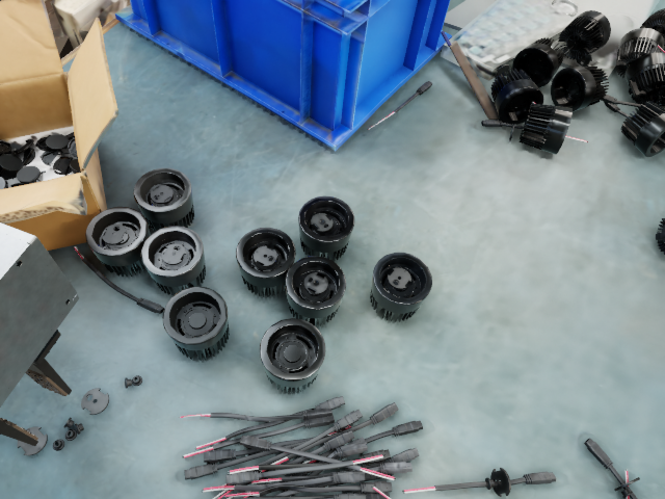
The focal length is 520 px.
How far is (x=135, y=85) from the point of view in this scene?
2.327 ft

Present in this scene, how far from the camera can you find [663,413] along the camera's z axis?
52.1cm

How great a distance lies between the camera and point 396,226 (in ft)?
2.027

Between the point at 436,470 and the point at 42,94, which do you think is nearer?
the point at 436,470

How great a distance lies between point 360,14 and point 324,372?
36.7 centimetres

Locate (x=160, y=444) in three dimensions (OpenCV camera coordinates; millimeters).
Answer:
(-155, 176, 470)

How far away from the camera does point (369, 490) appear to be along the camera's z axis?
0.452 meters

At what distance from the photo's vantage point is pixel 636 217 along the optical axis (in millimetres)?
652

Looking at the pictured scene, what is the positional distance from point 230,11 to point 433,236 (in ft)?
1.208

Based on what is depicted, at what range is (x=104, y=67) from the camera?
0.493 m

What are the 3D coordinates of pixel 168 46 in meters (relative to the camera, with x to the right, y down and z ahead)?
(-0.231, -0.287, 0.735)

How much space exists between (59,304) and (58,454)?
17.5 centimetres

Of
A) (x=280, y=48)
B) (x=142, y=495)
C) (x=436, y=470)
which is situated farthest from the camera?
(x=280, y=48)

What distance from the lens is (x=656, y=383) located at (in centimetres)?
53.7

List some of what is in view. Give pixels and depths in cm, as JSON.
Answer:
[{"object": "assembled lamp housing", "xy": [548, 135], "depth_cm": 66.1}, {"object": "black cable", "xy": [210, 470], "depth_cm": 45.6}, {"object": "black cup housing", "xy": [168, 235], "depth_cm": 53.5}]

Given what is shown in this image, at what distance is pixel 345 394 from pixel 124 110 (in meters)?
0.467

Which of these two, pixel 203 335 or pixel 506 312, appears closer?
pixel 203 335

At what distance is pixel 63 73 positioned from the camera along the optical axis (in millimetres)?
577
